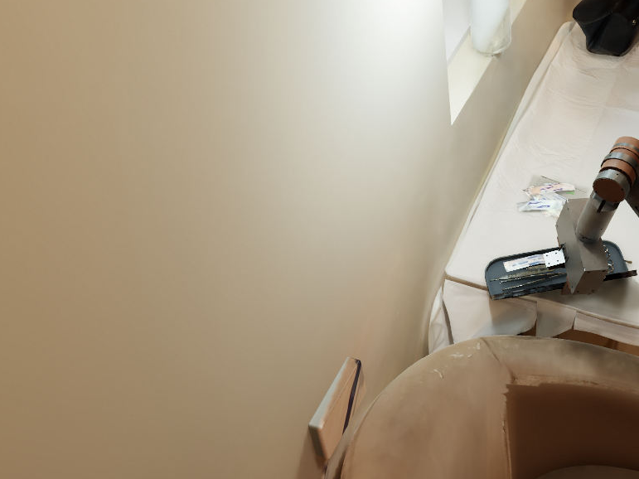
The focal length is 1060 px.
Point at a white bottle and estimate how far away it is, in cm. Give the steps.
Pixel: (489, 8)
Opposite edges: (470, 25), (511, 24)
Apparent size = √((511 − 470)² + (25 − 24)²) = 41 px
True size ≈ 7.7 cm
Depth = focal length × true size / apparent size = 1060 × 7.7 / 41 = 199.1 cm
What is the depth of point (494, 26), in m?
2.015
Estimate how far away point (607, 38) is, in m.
2.416
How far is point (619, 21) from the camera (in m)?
2.389
